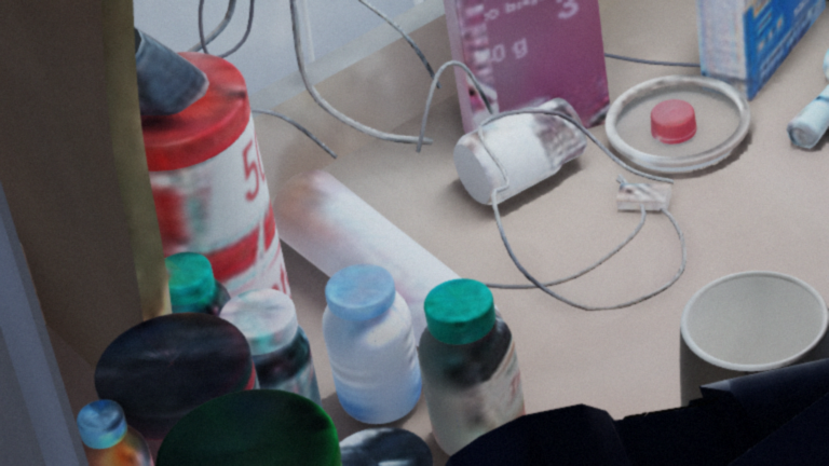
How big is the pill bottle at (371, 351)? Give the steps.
True size ≈ 10.3 cm
Opposite edges: (354, 264), (386, 422)
Apparent size = √((386 − 354)² + (422 − 264)²) = 161 px
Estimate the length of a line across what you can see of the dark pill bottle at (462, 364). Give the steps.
True size ≈ 5.8 cm
Opposite edges: (421, 373), (516, 354)
Apparent size = √((516 − 421)² + (373 − 354)²) = 97 px
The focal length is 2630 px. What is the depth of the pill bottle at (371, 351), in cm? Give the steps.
Depth = focal length × true size / apparent size = 2630 × 10.3 / 161 = 168.3 cm
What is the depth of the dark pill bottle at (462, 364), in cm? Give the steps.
Depth = focal length × true size / apparent size = 2630 × 5.8 / 97 = 157.3 cm
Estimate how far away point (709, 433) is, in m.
1.03
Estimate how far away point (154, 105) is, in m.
1.60
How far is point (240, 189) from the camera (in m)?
1.63
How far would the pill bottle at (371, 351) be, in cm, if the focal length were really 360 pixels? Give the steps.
Depth = focal length × true size / apparent size = 360 × 10.3 / 161 = 23.0 cm
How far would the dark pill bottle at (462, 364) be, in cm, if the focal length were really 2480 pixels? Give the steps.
Depth = focal length × true size / apparent size = 2480 × 5.8 / 97 = 148.3 cm
